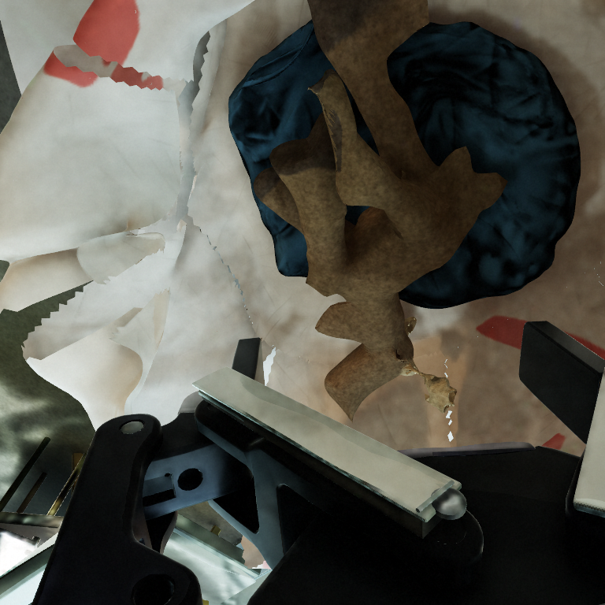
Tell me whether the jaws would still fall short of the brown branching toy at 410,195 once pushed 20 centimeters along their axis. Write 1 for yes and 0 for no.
0

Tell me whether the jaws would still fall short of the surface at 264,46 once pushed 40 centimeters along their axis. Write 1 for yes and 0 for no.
0

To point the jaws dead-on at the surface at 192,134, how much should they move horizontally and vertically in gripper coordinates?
left by 9.3 centimeters, then up by 6.4 centimeters

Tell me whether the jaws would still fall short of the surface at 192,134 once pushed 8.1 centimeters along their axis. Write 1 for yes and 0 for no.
1

